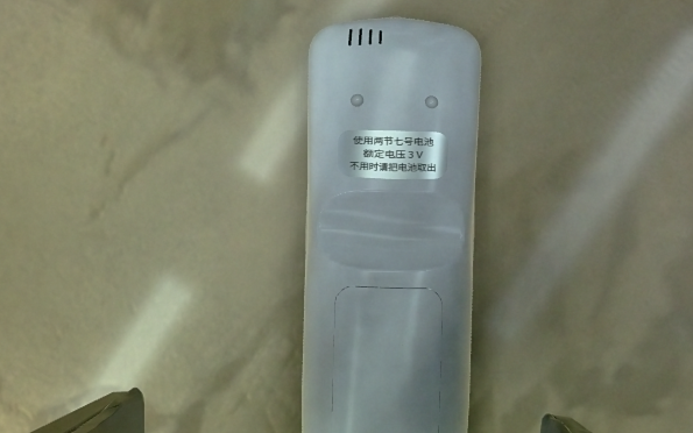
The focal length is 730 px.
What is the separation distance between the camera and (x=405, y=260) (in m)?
0.186

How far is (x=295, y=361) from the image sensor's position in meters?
0.209

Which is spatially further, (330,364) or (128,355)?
(128,355)

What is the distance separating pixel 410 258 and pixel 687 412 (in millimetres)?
93

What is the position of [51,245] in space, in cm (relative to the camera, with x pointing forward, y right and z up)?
(21.0, -8.4, -0.8)

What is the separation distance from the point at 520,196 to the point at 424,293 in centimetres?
4.2

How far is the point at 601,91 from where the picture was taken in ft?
0.658

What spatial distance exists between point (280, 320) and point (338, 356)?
0.028 m

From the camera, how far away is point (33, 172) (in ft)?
0.686

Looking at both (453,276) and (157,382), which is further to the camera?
(157,382)

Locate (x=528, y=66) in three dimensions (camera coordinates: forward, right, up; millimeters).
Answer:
(201, 50, 41)

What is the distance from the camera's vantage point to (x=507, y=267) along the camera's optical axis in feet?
0.671

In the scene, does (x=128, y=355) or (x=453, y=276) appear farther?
(x=128, y=355)

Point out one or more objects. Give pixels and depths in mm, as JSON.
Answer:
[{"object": "white remote control", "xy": [382, 201], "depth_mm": 185}, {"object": "white battery cover", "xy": [389, 385], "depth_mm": 185}]

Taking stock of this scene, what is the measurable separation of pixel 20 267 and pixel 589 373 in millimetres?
164

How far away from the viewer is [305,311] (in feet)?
0.643

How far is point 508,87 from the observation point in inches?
7.94

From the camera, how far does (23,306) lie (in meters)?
0.211
